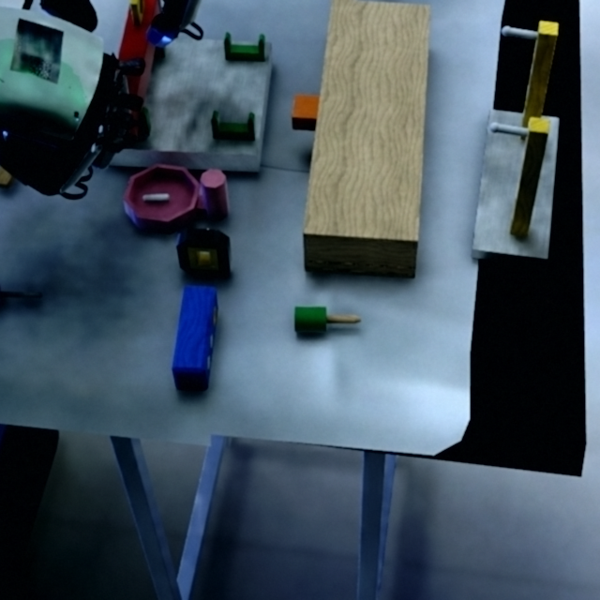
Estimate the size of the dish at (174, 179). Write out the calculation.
True size ≈ 8.1 cm
Edges: (124, 195), (228, 205)
Apparent size = √((228 − 124)² + (205 − 195)²) = 104 px
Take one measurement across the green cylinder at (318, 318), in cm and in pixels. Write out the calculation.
True size ≈ 4.8 cm
Edges: (294, 318), (360, 320)
Apparent size = √((360 − 294)² + (320 − 318)²) = 66 px
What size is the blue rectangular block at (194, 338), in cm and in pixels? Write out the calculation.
True size ≈ 7.7 cm
Edges: (188, 389), (201, 286)
Apparent size = √((201 − 188)² + (389 − 286)²) = 104 px
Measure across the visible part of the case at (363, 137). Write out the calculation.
True size ≈ 8.4 cm
Edges: (315, 135), (423, 141)
Apparent size = √((423 − 315)² + (141 − 135)²) = 108 px
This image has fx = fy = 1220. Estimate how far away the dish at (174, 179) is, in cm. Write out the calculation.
Distance from the camera = focal length × true size / apparent size = 1220 × 8.1 / 104 = 95.0 cm
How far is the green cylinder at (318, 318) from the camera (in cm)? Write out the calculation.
Distance from the camera = focal length × true size / apparent size = 1220 × 4.8 / 66 = 88.7 cm
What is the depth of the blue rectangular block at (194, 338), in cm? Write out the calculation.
Distance from the camera = focal length × true size / apparent size = 1220 × 7.7 / 104 = 90.3 cm
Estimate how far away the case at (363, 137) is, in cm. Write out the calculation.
Distance from the camera = focal length × true size / apparent size = 1220 × 8.4 / 108 = 94.9 cm
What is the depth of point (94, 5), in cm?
109.5
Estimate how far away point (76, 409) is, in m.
0.852
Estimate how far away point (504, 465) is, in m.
0.858
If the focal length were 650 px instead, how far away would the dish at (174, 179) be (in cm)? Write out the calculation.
Distance from the camera = focal length × true size / apparent size = 650 × 8.1 / 104 = 50.6 cm
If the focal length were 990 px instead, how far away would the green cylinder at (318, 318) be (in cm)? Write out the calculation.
Distance from the camera = focal length × true size / apparent size = 990 × 4.8 / 66 = 72.0 cm
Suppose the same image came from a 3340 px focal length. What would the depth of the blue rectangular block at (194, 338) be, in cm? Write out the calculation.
Distance from the camera = focal length × true size / apparent size = 3340 × 7.7 / 104 = 247.3 cm
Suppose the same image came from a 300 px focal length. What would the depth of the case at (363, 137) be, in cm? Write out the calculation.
Distance from the camera = focal length × true size / apparent size = 300 × 8.4 / 108 = 23.3 cm
